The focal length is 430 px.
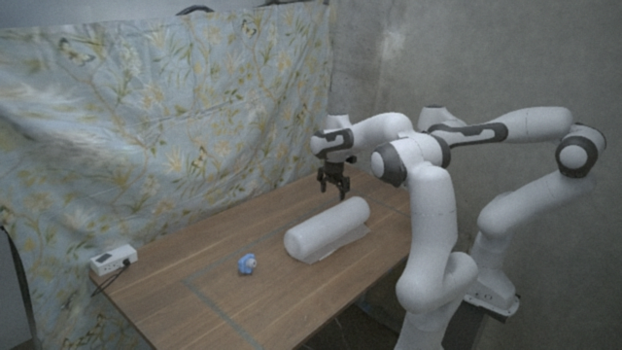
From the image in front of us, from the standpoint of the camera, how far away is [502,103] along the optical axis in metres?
1.860

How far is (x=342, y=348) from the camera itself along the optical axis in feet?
7.916

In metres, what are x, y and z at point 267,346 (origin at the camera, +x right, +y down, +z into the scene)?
(-0.130, 0.517, 1.297)

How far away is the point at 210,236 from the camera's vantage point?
1.755 metres

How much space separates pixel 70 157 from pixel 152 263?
509mm

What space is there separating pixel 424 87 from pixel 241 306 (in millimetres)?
1331

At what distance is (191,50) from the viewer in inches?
57.88

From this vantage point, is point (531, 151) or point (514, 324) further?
point (514, 324)

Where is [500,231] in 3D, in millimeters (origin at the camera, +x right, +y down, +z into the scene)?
(601, 181, 1368)

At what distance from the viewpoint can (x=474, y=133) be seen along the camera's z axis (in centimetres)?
135.4

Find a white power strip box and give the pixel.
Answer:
(103, 267)

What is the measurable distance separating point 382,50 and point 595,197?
3.785ft

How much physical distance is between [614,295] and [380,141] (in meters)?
1.345

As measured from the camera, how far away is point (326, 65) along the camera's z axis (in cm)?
219.9

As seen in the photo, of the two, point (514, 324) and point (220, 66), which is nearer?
point (220, 66)

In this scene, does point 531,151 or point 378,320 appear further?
point 378,320

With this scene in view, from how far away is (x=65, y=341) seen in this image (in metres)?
1.480

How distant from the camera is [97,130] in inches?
49.98
